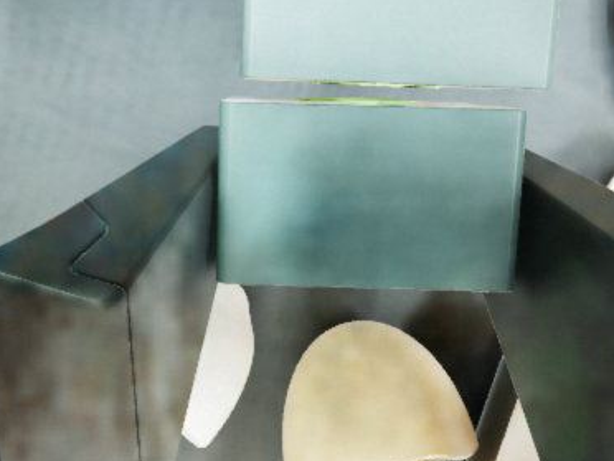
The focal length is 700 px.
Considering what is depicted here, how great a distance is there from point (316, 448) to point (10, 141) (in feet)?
0.33

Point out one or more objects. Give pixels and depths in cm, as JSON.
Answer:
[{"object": "beige eggshell", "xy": [363, 367], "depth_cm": 15.0}]

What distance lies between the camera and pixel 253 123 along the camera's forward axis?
0.08 m

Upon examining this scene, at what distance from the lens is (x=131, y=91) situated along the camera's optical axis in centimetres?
16.4

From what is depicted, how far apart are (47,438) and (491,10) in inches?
2.49

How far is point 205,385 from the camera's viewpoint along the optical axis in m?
0.14

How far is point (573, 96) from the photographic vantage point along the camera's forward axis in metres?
0.17

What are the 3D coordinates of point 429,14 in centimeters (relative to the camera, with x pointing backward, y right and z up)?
(-7.8, 1.4, 2.4)

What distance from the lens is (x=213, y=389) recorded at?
0.15 m

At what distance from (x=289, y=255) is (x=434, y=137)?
0.02 metres

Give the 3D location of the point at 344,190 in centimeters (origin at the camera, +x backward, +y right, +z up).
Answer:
(-8.2, 0.4, 0.5)

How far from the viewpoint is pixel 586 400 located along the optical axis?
0.245 ft

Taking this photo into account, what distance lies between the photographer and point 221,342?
0.15 metres

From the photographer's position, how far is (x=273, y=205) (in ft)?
0.27
